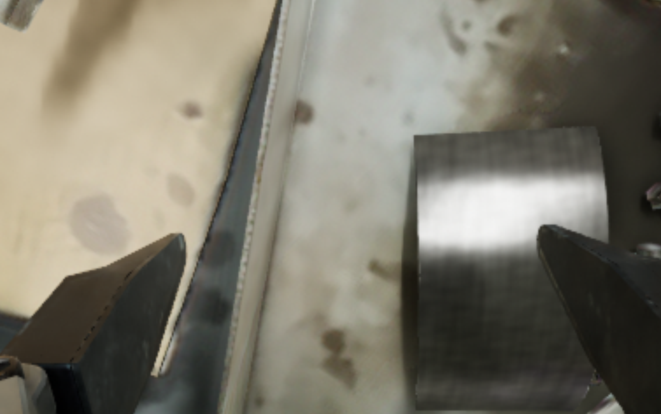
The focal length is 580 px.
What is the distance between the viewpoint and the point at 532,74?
209mm

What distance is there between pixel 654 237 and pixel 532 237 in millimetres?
55

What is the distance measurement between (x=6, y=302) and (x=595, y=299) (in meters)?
0.232

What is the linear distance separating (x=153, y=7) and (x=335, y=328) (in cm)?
13.9

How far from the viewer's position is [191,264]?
0.758 ft

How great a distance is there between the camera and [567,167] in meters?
0.202

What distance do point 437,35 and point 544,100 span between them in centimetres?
4.4

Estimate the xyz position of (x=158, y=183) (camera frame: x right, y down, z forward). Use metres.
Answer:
(-0.067, -0.009, 0.226)

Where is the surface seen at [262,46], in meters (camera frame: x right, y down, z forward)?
(-0.025, -0.057, 0.213)

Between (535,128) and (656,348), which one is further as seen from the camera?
(535,128)

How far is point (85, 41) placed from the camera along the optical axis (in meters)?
0.217

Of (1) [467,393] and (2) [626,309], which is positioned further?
(1) [467,393]

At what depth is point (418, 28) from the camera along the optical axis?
20.9 cm

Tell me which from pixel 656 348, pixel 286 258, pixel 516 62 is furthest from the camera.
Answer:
pixel 286 258

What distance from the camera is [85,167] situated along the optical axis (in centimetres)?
22.7

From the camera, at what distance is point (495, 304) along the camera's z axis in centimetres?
20.0

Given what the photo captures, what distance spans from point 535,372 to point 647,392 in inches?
5.11

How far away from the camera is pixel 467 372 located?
212 millimetres

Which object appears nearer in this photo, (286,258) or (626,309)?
(626,309)

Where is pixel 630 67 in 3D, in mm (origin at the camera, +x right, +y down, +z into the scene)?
(103, -47, 206)

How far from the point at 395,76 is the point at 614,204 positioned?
0.305 ft

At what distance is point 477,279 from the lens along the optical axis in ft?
0.654

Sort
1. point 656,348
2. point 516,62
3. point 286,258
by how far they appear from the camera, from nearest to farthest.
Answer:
point 656,348 < point 516,62 < point 286,258
